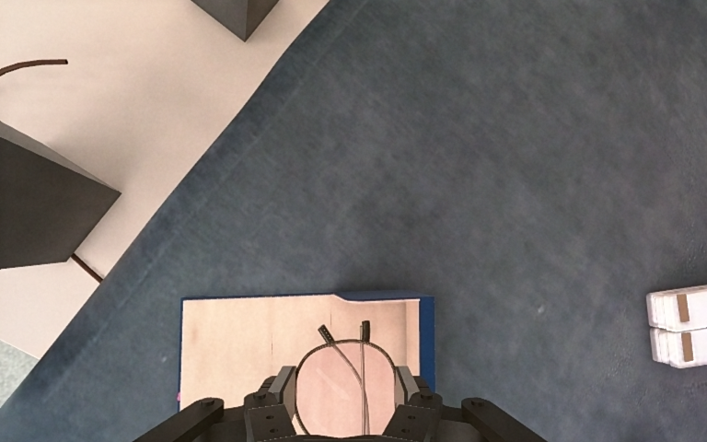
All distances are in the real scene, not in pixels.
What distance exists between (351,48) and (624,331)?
32.2cm

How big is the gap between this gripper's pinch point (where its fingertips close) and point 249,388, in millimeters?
72

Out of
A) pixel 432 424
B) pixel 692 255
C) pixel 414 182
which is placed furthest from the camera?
pixel 692 255

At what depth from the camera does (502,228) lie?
0.956 ft

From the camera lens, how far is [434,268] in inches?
10.69

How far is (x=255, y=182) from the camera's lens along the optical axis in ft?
0.777

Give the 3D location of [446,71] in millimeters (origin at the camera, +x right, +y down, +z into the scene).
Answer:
(70, -112, 284)

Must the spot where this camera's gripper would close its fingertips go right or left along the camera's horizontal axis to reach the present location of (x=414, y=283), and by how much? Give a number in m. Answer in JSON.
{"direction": "right", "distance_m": 0.047}

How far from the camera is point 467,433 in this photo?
13.7cm

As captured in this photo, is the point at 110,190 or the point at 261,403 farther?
the point at 110,190

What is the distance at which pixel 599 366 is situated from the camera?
313mm

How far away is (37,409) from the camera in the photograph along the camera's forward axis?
7.74 inches

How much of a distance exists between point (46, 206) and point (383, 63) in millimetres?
435

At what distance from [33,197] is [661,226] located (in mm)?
631

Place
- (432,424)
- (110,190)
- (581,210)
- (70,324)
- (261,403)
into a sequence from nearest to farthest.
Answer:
(432,424)
(261,403)
(70,324)
(581,210)
(110,190)

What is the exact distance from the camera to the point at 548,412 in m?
0.295

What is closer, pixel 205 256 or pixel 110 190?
pixel 205 256

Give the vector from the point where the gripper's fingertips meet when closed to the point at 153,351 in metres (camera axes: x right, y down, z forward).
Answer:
(-0.109, -0.009, 0.027)

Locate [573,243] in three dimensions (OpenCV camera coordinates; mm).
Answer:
(181, 19, 312)

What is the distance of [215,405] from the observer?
140 mm

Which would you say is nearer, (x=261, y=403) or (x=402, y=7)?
(x=261, y=403)

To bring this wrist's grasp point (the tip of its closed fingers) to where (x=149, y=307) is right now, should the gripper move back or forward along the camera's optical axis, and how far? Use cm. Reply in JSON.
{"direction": "forward", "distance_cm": 2.7}

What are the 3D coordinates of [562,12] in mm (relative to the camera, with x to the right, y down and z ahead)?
(177, -177, 323)

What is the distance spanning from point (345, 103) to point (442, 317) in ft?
0.539

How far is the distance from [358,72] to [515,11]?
151mm

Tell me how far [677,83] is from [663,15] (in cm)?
6.6

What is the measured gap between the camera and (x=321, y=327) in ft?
0.648
